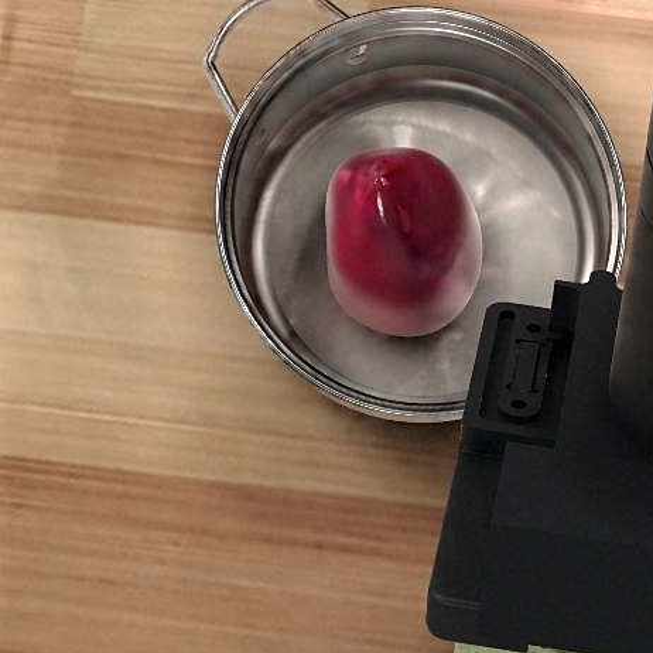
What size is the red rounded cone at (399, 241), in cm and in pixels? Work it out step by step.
Physical size ≈ 3.8 cm
Edge pixels: (326, 241), (481, 241)
Size in the image = 481 − 326 = 155 px
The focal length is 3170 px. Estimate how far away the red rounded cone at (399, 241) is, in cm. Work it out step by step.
Depth = focal length × physical size ÷ size in the image = 3170 × 3.8 ÷ 155 = 77.7 cm
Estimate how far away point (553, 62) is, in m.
0.75
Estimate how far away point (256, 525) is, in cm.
75.3
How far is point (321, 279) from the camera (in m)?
0.77
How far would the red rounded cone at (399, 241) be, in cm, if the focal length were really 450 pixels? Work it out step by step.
Depth = focal length × physical size ÷ size in the image = 450 × 3.8 ÷ 155 = 11.0 cm
